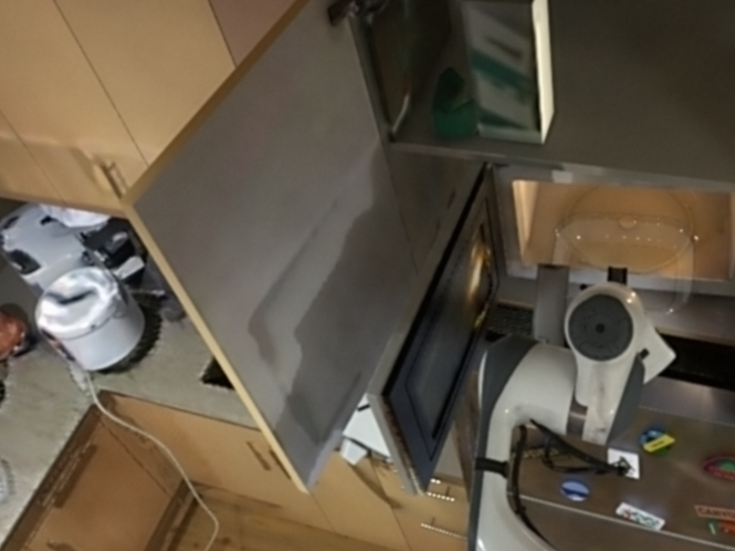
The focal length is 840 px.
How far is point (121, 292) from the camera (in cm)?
243.5
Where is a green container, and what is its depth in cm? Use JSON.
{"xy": [451, 89], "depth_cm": 117.7}
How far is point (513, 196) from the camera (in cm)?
128.7
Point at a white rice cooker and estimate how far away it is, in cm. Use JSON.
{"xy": [96, 318], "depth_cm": 236.1}
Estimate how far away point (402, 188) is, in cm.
134.5
